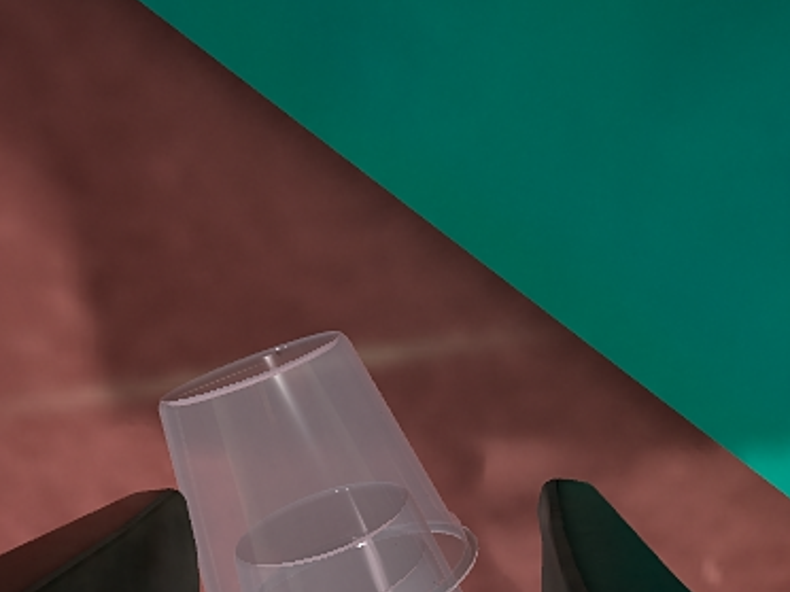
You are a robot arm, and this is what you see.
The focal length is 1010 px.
Does the cup at x=311, y=544 lie closer than 1 centimetre to the tips of the claw? Yes or no? No.
